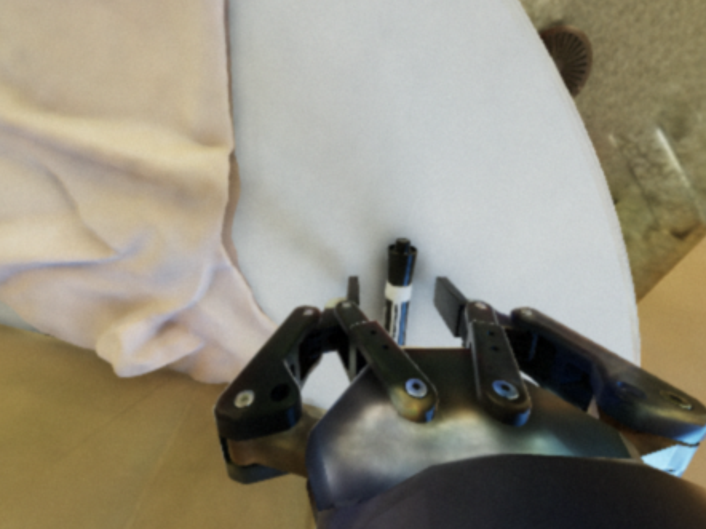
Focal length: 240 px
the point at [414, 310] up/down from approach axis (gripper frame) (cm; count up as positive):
-2.2
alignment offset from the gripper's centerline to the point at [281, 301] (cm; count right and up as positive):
(-8.1, -1.4)
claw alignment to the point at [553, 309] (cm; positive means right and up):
(+11.8, -2.0)
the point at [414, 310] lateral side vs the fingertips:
right
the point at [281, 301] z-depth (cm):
17.8
